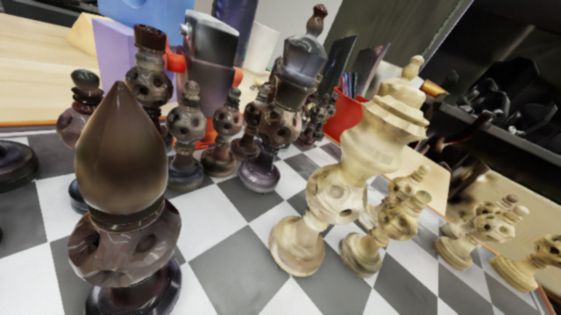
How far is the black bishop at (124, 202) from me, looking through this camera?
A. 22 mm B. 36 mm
B
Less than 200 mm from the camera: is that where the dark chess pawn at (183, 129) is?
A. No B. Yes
B
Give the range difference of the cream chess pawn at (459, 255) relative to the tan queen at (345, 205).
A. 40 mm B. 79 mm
B
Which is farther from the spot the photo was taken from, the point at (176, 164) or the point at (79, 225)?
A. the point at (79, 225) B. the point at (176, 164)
B
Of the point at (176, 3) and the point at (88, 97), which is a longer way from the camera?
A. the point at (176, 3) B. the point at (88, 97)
A
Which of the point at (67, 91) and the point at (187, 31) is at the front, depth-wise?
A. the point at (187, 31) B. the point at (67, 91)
A
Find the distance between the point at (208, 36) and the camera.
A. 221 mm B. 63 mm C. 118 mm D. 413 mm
C
